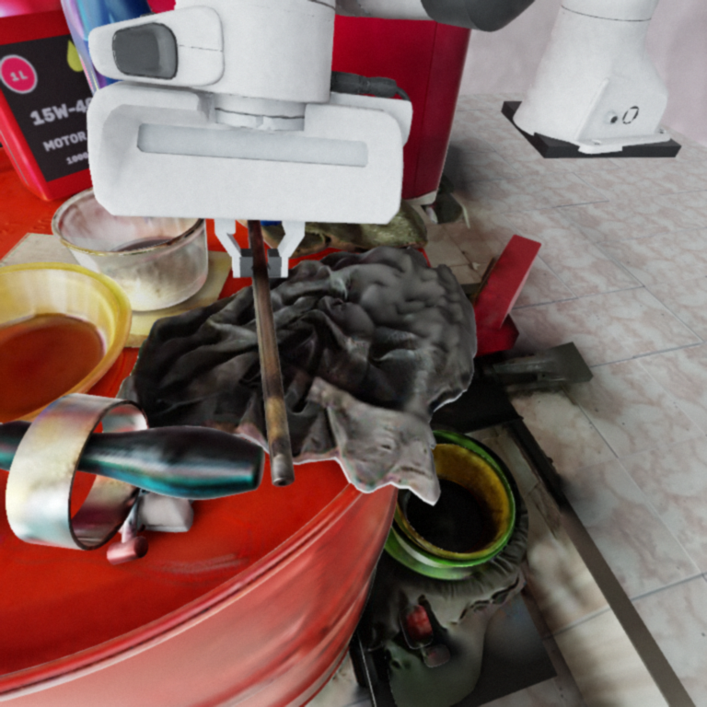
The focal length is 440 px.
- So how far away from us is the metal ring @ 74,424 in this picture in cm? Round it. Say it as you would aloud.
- eighteen centimetres
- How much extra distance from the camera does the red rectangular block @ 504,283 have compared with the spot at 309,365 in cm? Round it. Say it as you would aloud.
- one hundred thirteen centimetres
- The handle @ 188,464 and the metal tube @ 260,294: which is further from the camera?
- the metal tube
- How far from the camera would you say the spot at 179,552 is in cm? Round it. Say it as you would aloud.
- twenty-four centimetres
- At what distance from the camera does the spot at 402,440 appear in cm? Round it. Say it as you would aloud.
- twenty-six centimetres
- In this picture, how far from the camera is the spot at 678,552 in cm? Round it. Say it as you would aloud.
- one hundred ten centimetres
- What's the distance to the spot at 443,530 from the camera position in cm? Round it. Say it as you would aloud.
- one hundred centimetres
